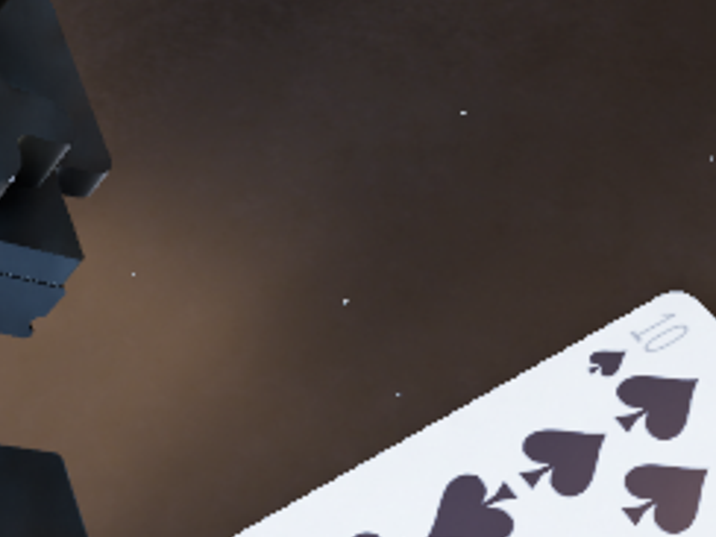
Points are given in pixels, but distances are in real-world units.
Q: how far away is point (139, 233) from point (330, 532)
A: 7.2 centimetres.
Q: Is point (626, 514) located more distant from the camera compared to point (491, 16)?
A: No.
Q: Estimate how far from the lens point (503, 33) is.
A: 33.3 centimetres.
